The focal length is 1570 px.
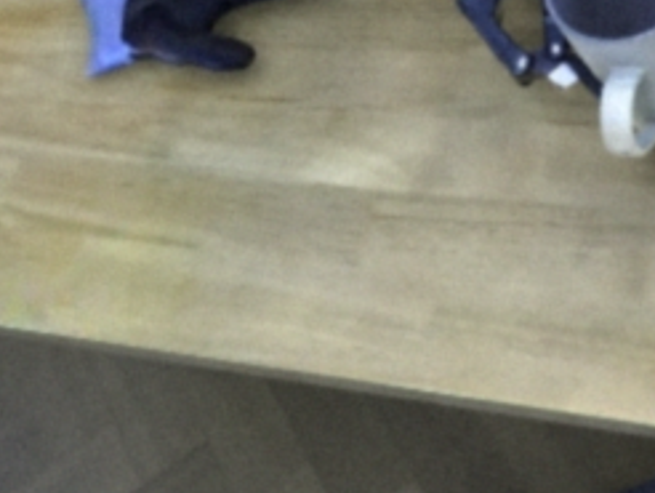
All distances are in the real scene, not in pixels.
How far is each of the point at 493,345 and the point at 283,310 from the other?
141 mm

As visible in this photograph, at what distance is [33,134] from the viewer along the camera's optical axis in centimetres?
110.6

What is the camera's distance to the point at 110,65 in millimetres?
1086

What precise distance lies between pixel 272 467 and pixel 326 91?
0.778 metres

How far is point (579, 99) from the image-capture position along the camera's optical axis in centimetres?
93.2

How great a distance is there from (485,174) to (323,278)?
0.117 m

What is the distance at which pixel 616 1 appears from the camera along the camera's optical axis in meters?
0.862

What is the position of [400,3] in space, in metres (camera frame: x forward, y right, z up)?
(1.012, 0.047, 0.155)

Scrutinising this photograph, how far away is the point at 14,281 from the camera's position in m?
1.065

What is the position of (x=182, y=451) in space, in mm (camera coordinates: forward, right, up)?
(1765, -163, -231)

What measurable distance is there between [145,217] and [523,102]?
0.263 metres

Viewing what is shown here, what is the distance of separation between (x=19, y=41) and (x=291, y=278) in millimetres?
314

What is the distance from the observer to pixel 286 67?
3.388 ft

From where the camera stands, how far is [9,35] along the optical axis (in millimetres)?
1151

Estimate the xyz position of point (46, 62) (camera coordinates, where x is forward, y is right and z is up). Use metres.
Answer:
(1.125, -0.200, 0.131)

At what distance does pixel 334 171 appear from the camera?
0.987 m

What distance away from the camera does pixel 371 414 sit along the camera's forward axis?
168.2cm
